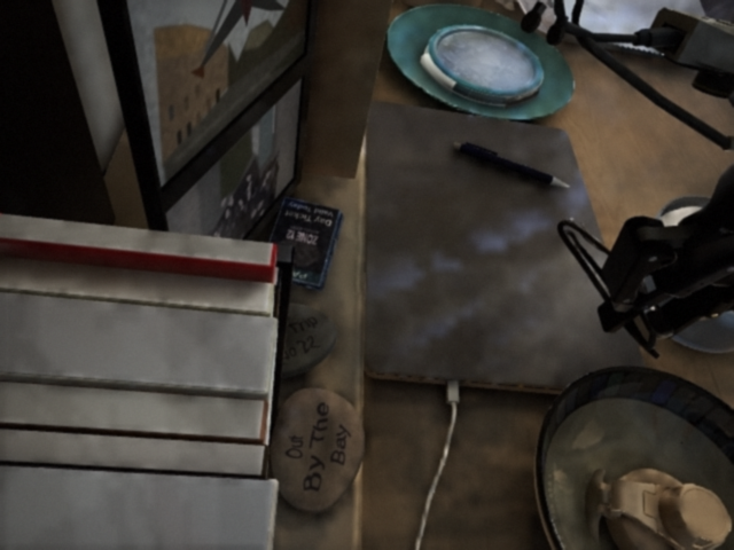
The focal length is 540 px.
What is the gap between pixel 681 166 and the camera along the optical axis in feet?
2.307

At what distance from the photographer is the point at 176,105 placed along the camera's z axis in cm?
29.2

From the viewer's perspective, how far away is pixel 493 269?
0.516 m

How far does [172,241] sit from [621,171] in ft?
2.057

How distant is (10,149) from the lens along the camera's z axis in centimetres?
29.7

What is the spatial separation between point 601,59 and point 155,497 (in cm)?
27.0

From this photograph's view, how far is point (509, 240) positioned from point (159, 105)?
36.8cm

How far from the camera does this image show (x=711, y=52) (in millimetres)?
280

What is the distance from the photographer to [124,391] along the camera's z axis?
0.171 metres

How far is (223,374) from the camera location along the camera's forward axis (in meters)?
0.178

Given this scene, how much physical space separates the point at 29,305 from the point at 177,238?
0.171 feet

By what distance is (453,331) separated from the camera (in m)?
0.465

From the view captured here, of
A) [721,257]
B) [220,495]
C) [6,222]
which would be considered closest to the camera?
[220,495]

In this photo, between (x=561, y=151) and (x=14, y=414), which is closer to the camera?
(x=14, y=414)

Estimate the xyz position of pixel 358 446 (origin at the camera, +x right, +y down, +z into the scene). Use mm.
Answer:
(-6, 122, 384)

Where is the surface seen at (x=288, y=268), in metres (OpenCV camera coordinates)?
(-0.035, -0.003, 0.242)

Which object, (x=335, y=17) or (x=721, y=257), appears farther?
(x=335, y=17)
